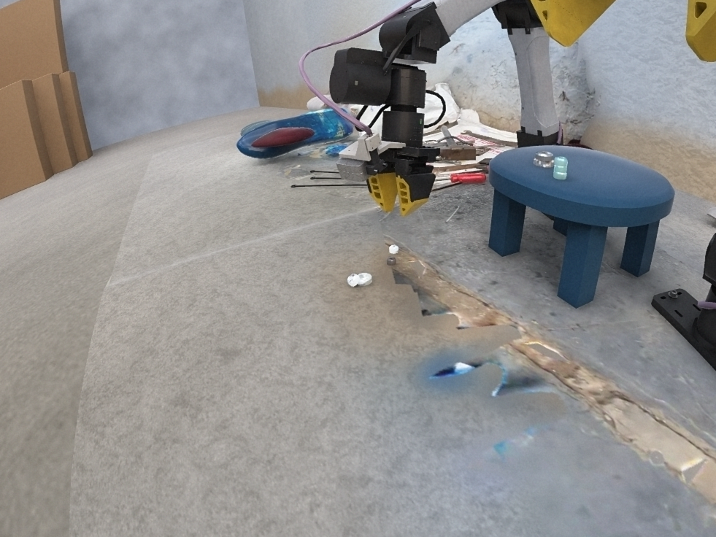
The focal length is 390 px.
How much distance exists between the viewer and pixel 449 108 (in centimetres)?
134.6

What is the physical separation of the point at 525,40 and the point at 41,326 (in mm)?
920

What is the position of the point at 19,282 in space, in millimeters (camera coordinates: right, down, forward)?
(-784, 34, 656)

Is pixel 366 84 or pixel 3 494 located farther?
pixel 366 84

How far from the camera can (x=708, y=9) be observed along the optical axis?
67 millimetres

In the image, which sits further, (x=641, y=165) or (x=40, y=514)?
(x=641, y=165)

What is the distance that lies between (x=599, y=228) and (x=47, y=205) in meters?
1.873

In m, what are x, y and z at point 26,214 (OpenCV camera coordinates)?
(-1.437, -0.233, 1.238)

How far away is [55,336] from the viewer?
453 millimetres

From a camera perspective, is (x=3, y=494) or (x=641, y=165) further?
(x=641, y=165)

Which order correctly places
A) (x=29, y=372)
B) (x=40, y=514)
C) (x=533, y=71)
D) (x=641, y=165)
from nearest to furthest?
(x=40, y=514) < (x=29, y=372) < (x=641, y=165) < (x=533, y=71)

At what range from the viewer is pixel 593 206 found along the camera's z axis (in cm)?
34.5

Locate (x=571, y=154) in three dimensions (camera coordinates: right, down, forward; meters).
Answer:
(0.315, -0.168, 0.495)

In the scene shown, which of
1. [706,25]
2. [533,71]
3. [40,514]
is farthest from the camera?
[533,71]

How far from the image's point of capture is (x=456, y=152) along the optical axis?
3.363 feet

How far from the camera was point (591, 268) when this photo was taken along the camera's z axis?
1.288ft

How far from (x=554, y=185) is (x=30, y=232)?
4.799 feet

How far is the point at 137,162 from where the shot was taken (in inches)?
67.79

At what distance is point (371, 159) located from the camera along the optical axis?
443mm

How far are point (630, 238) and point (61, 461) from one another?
73.4cm

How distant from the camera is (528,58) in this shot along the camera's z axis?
538mm

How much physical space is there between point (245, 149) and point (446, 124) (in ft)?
2.398

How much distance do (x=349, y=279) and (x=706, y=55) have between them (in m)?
0.456
